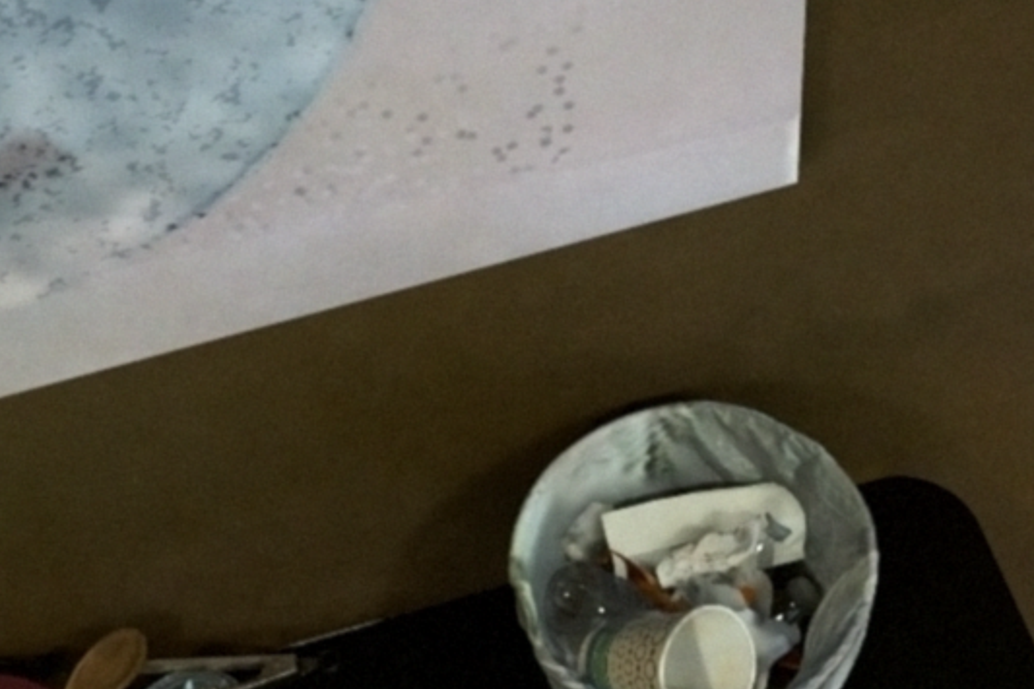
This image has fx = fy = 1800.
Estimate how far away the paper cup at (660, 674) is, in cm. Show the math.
Actual size ≈ 12.0 cm
Endpoints: (594, 687), (754, 656)
Apparent size = √((754 − 594)² + (687 − 656)²) = 163 px
Distance from the camera = focal length × actual size / apparent size = 1800 × 12.0 / 163 = 132.5 cm
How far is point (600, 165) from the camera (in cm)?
113.8
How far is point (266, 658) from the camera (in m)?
1.53
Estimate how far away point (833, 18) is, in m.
1.15
